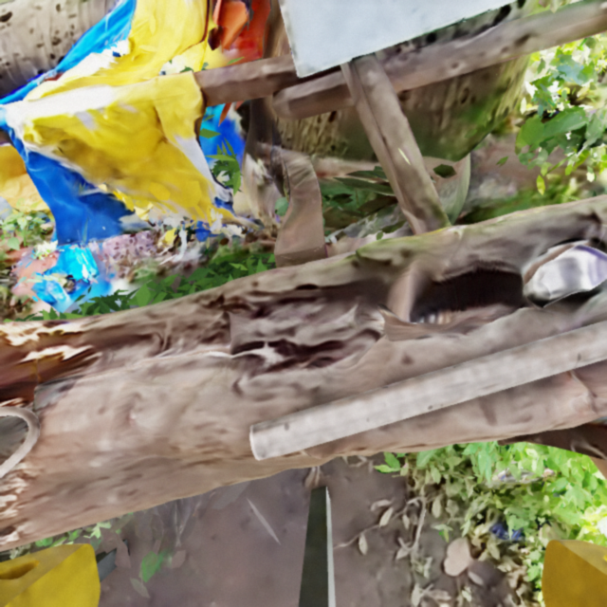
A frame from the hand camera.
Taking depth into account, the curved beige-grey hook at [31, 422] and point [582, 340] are 43.7 cm apart.
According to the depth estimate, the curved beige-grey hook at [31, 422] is 34.9 cm from the camera.
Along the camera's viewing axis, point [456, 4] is 59.6 cm out.
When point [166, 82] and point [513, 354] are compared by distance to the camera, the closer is point [513, 354].
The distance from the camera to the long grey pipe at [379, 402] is 31.0 cm.
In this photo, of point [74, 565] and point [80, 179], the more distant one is point [80, 179].
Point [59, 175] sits 75.8 cm from the camera.
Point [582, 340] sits 31.1 cm from the camera.
